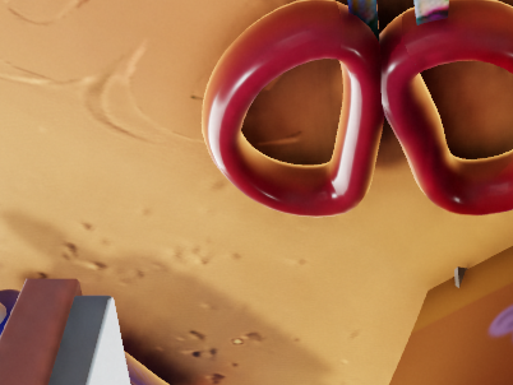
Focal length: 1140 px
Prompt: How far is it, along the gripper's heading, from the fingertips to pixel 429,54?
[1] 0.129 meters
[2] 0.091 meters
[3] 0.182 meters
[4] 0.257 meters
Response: 2

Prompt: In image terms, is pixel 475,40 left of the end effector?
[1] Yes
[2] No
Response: 2

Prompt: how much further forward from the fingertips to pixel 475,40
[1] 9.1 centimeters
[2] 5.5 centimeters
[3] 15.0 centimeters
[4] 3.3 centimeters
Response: 1

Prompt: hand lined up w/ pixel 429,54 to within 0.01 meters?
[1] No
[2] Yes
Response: 1

